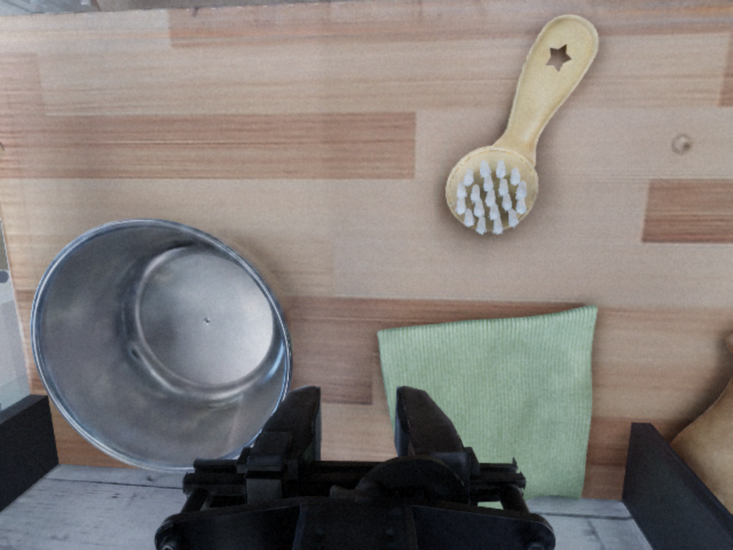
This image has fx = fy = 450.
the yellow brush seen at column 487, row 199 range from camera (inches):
7.4
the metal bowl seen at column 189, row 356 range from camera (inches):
9.6
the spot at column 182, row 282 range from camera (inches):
9.3
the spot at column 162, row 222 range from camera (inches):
7.1
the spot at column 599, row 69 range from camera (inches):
7.8
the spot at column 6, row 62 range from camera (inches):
8.7
